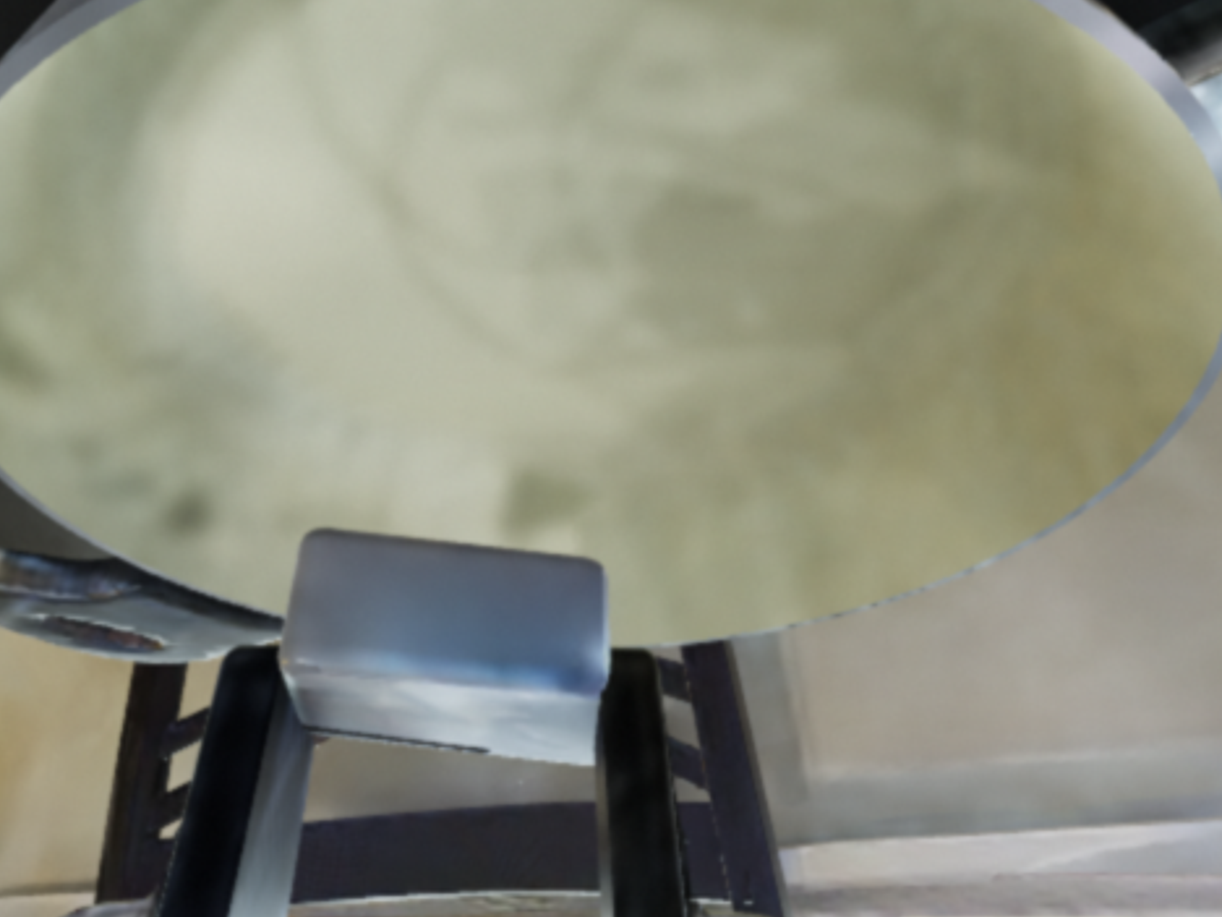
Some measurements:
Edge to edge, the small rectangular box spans 0.035 m.
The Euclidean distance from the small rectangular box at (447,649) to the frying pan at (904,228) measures 0.199 m.
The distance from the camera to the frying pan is 0.251 m.
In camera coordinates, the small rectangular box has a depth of 0.097 m.
